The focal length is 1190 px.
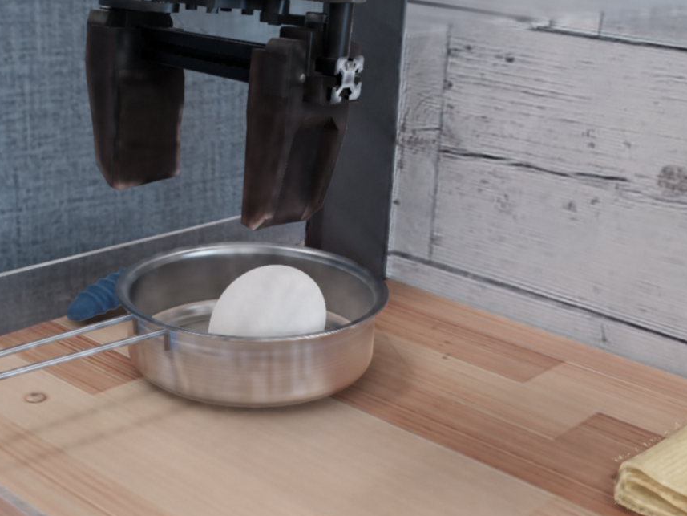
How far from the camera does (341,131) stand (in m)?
0.326

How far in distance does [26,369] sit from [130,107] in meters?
0.086

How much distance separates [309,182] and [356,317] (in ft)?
0.439

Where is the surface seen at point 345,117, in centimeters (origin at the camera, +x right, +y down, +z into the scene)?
(0.1, -3.8, 32.6)

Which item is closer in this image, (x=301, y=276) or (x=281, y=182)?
(x=281, y=182)

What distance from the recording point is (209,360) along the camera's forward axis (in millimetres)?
393

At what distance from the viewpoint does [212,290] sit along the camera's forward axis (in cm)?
47.6

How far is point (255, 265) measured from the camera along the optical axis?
476 mm

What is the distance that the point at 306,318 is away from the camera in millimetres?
399

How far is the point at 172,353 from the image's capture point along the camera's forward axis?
15.69 inches

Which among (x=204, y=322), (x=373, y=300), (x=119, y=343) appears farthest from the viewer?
(x=204, y=322)

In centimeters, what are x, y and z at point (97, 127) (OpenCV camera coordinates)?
(-7.5, -4.0, 36.0)

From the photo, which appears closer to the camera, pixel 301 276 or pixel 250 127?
pixel 250 127

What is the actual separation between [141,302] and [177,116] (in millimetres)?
101

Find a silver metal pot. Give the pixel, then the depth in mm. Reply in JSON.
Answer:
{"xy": [256, 370], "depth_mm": 393}

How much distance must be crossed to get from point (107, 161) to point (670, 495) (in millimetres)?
193

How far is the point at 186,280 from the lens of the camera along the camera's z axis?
0.468m

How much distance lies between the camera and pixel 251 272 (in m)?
0.415
